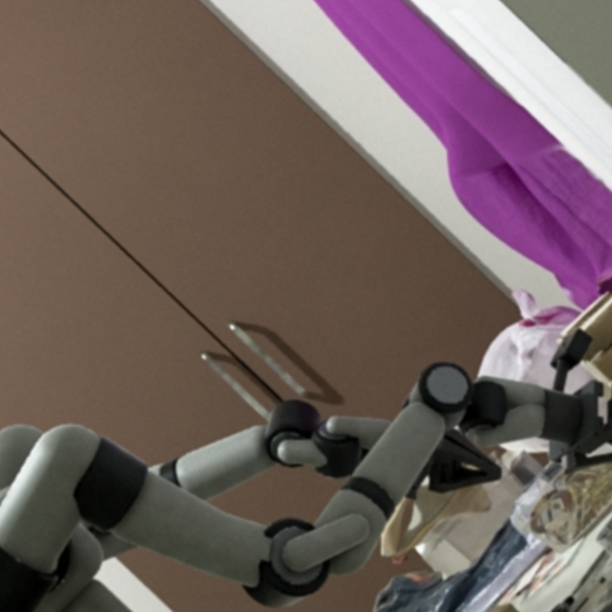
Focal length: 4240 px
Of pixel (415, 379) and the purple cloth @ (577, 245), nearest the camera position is the purple cloth @ (577, 245).
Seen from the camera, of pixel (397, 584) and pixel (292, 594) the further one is pixel (397, 584).
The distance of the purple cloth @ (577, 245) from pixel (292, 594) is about 0.86 m.
